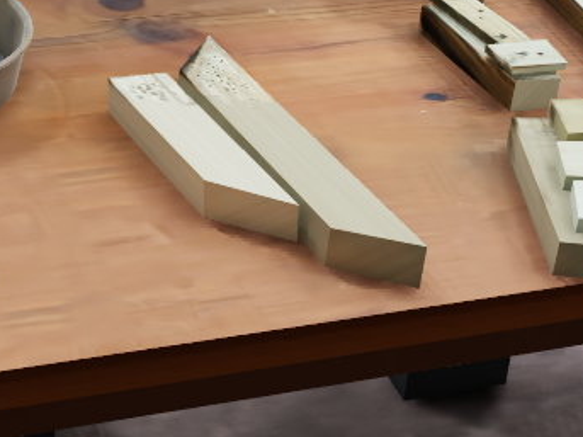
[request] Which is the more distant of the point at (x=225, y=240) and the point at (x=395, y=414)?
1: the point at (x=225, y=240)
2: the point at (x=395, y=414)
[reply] 2
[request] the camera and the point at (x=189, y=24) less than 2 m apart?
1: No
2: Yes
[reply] 2
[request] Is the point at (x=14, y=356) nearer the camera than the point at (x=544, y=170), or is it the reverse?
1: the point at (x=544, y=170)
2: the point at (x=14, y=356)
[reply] 2
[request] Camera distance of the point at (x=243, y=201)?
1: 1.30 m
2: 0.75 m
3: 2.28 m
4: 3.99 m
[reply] 1
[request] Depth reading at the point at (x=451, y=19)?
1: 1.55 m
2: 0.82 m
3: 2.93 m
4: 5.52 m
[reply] 1
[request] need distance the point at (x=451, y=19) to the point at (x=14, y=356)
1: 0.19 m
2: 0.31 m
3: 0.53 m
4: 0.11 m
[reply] 3
